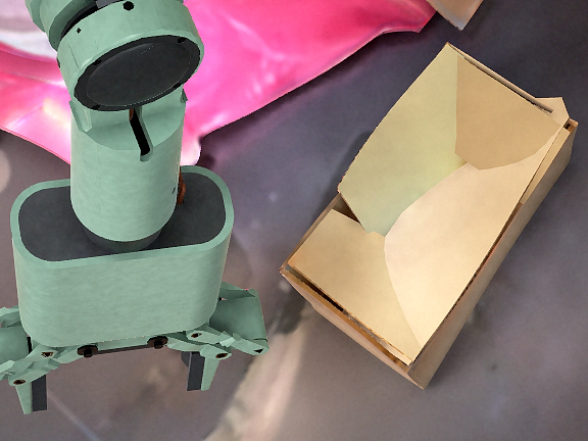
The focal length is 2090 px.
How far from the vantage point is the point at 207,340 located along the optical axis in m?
1.041

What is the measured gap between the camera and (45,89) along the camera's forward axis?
4.258 feet

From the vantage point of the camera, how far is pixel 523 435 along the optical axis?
1.272 metres

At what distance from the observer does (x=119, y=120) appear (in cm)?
84.3

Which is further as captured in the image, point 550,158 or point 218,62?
point 218,62

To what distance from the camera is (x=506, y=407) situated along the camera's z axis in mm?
1276

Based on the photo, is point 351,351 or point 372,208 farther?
point 351,351

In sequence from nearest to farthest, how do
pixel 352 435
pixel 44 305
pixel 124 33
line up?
1. pixel 124 33
2. pixel 44 305
3. pixel 352 435

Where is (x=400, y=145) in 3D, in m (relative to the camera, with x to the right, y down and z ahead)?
(0.061, -0.043, 1.190)

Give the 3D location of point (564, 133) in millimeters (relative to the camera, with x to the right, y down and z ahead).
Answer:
(154, -50, 1188)

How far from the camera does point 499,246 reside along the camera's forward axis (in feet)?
3.978

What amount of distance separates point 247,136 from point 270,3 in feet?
0.279

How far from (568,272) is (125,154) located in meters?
0.513

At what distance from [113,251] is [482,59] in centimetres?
45.9

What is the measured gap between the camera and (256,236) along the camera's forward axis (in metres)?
1.311

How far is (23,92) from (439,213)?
28.8 centimetres

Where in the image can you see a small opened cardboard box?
(396, 289)

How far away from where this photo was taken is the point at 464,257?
3.844 ft
